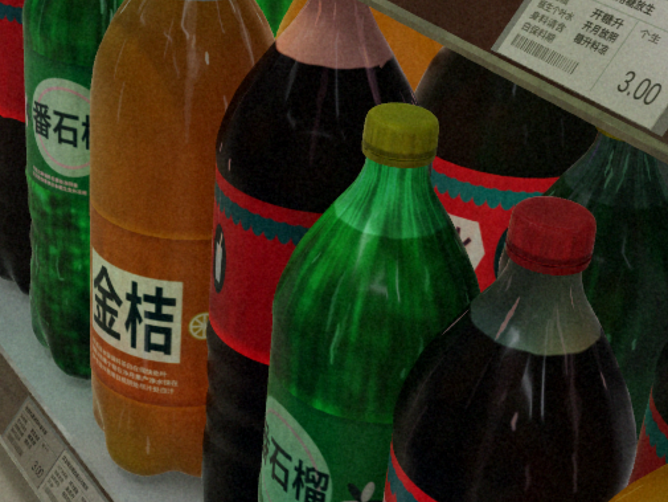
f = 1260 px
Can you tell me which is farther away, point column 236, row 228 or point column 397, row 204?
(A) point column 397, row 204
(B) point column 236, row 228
(B) point column 236, row 228

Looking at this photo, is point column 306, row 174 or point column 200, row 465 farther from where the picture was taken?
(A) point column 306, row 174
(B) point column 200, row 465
(B) point column 200, row 465

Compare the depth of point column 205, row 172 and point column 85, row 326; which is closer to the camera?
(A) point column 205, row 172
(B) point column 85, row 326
(A) point column 205, row 172

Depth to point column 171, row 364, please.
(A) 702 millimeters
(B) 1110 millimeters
(A) 702 millimeters

